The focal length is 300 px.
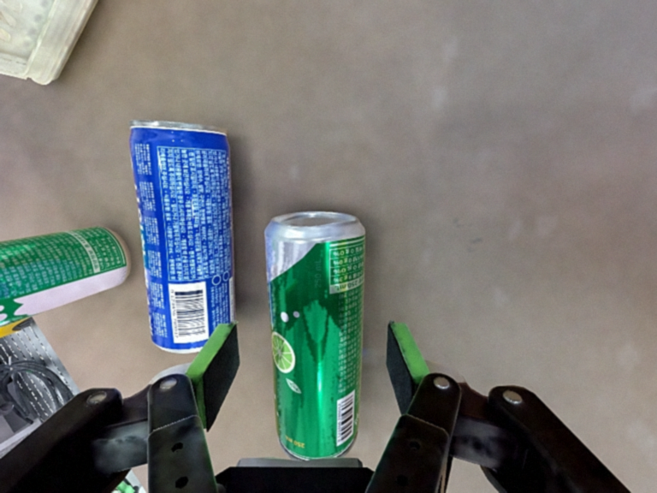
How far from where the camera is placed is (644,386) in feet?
0.48

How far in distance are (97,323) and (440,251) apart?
32.0 cm

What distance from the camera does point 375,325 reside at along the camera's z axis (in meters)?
0.19

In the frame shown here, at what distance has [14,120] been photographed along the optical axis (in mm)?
263

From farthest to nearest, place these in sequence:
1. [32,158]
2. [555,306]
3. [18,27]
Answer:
[32,158], [18,27], [555,306]

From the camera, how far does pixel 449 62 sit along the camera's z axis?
0.14 metres

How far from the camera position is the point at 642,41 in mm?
119

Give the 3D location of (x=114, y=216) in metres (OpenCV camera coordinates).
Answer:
(-0.178, -0.025, 0.247)

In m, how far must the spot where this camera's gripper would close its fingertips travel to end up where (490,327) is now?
0.10

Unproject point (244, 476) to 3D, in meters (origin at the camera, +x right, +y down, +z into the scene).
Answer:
(-0.019, 0.052, 0.068)

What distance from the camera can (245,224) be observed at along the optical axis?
20.4 centimetres

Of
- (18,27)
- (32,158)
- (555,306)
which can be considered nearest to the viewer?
(555,306)

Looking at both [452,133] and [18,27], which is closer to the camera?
[452,133]

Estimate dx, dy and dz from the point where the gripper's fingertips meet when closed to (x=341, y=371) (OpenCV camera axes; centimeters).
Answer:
(1.4, 2.1, 0.6)

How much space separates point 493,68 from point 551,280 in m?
0.11

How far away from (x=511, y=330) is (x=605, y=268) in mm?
52

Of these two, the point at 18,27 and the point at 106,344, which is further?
the point at 106,344

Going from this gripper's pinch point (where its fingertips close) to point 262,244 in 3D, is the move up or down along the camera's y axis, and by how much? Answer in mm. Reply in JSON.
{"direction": "up", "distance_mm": 45}

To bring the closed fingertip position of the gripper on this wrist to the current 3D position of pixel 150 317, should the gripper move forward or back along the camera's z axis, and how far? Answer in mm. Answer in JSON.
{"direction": "forward", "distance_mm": 35}

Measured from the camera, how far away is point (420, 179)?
0.16 meters

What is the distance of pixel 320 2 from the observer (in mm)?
156

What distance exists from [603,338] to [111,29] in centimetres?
35.1

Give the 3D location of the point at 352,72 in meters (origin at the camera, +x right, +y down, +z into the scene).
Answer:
(0.013, -0.093, 0.159)

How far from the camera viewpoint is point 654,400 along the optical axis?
145 mm

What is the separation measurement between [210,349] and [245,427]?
0.18 metres

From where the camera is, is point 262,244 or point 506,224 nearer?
point 506,224
